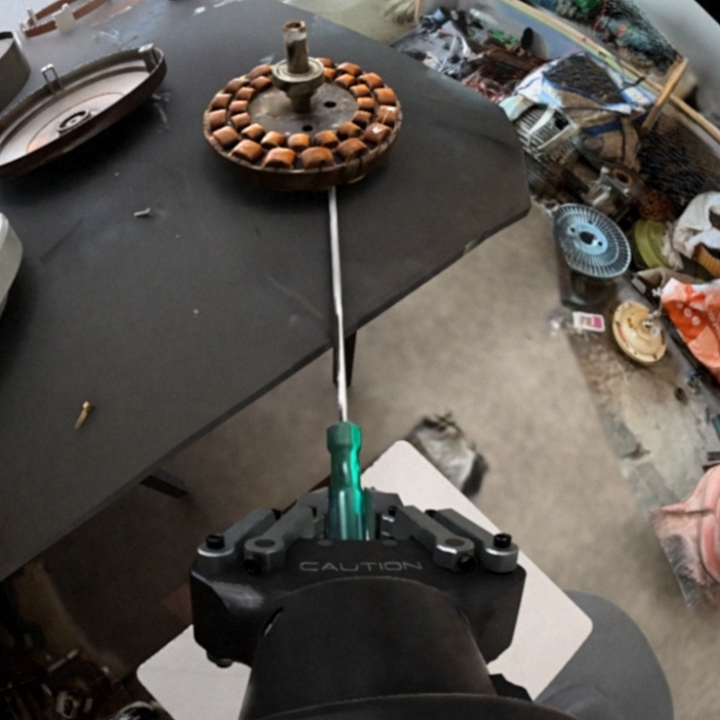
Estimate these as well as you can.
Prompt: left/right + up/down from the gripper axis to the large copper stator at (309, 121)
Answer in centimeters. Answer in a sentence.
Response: Aligning the claw with the large copper stator at (309, 121) in gripper coordinates takes 2.1 centimeters left and 23.6 centimeters up.

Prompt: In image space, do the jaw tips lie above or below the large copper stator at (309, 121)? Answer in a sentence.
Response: In the picture, the jaw tips are below the large copper stator at (309, 121).

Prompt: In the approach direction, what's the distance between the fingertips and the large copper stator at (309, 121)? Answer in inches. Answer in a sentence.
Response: Projected onto the approach axis, the distance from the fingertips to the large copper stator at (309, 121) comes to 2.8 inches.

